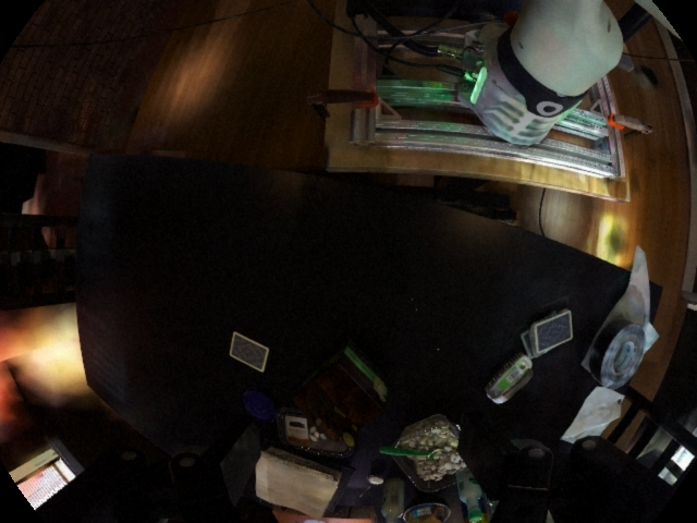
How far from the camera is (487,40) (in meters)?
0.259

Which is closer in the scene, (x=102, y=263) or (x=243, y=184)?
(x=243, y=184)

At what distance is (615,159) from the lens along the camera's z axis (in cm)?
30.0

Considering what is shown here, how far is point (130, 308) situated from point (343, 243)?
65.0cm

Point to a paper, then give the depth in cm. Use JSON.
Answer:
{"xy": [633, 307], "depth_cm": 37.7}

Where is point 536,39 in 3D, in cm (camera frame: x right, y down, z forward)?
(17.5, -20.7, 15.4)

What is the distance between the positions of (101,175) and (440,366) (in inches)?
42.53

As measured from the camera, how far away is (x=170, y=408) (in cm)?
61.7

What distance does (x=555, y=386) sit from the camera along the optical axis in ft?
1.418

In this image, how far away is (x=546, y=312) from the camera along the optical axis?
1.409ft

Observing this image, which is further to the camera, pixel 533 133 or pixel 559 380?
pixel 559 380

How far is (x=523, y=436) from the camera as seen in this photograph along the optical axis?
45.2 centimetres

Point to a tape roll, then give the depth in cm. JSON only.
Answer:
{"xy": [608, 342], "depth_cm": 36.6}

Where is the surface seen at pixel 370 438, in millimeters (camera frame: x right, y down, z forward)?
(48, 383, 512)

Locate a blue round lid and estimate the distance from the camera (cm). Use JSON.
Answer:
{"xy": [265, 412], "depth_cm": 54.3}

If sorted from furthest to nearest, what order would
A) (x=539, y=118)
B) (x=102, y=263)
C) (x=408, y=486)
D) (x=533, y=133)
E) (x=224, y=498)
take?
(x=102, y=263) → (x=408, y=486) → (x=533, y=133) → (x=539, y=118) → (x=224, y=498)

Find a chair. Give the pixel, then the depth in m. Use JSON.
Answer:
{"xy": [632, 392], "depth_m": 0.563}

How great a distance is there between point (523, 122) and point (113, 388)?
4.386 feet

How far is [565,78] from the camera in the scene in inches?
6.64

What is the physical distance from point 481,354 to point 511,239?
8.68 inches

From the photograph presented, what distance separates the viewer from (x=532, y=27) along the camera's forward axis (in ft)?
0.485
